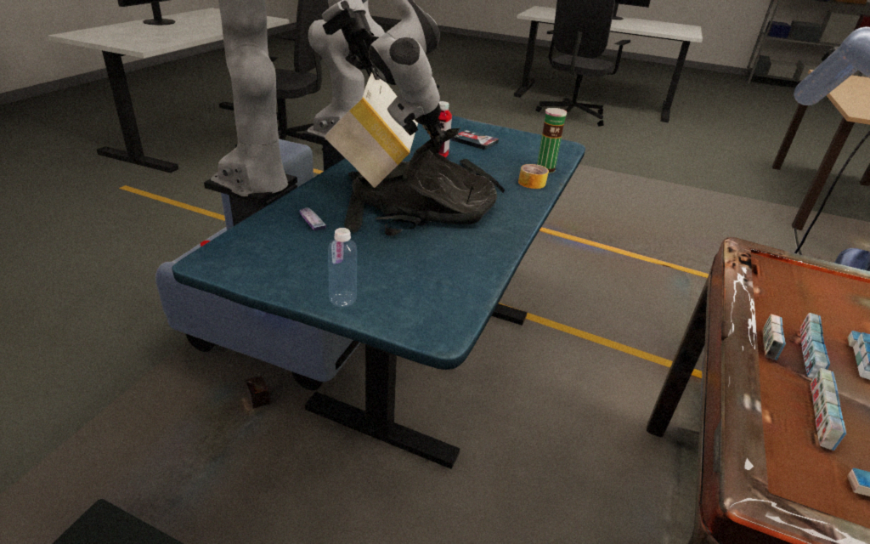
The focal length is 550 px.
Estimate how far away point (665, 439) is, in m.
1.943
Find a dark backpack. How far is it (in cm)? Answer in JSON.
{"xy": [443, 187], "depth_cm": 155.2}
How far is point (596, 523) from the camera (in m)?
1.657
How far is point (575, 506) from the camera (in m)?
1.700
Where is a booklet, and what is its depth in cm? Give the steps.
Position in the image: (367, 146)
Edges: (352, 107), (403, 158)
Apparent span = sqrt((403 - 352)^2 + (158 - 107)^2) = 72 px
Actual span ≈ 20.6 cm
Distance from the camera = focal length * actual span / apparent span = 550 * 20.6 / 72 = 157.4 cm
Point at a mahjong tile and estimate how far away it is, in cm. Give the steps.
Position in the image: (830, 427)
Edges: (822, 446), (840, 419)
Apparent span = sqrt((840 - 822)^2 + (446 - 419)^2) = 32 px
Actual span ≈ 5.5 cm
Distance from the camera = focal length * actual span / apparent span = 550 * 5.5 / 32 = 94.5 cm
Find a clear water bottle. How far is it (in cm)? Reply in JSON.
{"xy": [338, 258], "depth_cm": 111.1}
